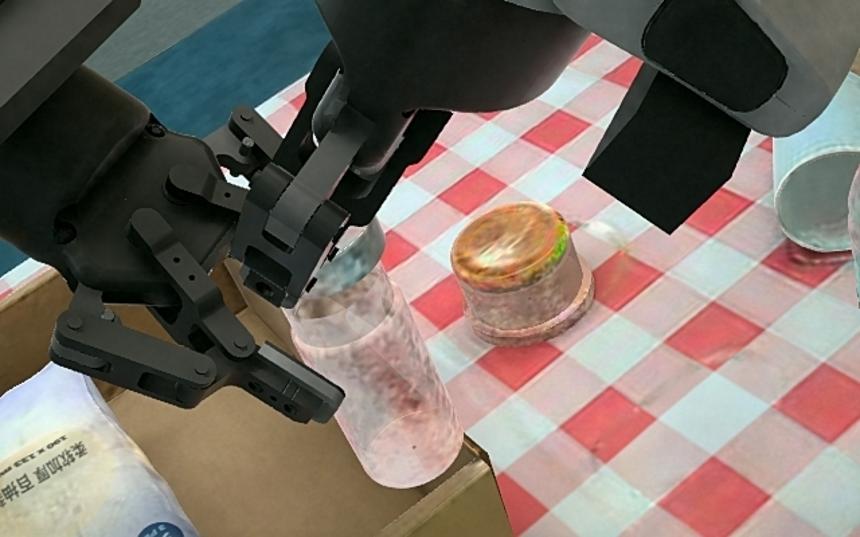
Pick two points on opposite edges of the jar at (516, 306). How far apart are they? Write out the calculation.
Physical size: about 8.3 cm
Opposite edges: (469, 327), (592, 275)
Size in pixels = sqrt((592 - 469)^2 + (327 - 275)^2) = 134 px
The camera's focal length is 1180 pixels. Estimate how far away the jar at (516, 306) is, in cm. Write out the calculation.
Distance from the camera = focal length * physical size / size in pixels = 1180 * 8.3 / 134 = 73.1 cm
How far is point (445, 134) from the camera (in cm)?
92.4
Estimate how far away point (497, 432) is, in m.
0.673
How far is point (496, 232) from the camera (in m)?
0.724
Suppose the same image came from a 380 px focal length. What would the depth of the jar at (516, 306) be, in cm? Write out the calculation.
Distance from the camera = focal length * physical size / size in pixels = 380 * 8.3 / 134 = 23.5 cm
